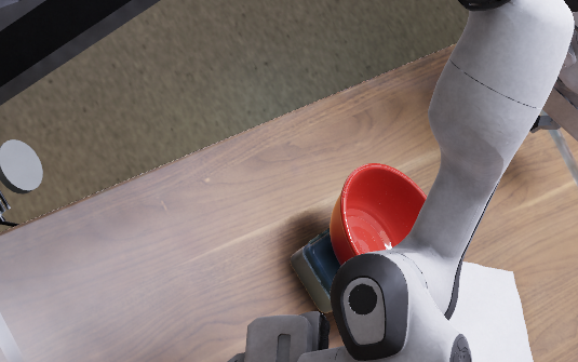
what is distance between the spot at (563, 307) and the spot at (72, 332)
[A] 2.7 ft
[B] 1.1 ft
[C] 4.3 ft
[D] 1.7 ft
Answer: A
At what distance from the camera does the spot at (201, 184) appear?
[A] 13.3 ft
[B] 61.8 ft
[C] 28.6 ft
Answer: A
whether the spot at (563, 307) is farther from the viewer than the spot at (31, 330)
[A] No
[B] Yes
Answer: B
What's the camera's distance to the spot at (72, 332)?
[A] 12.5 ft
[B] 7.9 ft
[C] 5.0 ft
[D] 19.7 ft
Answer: A
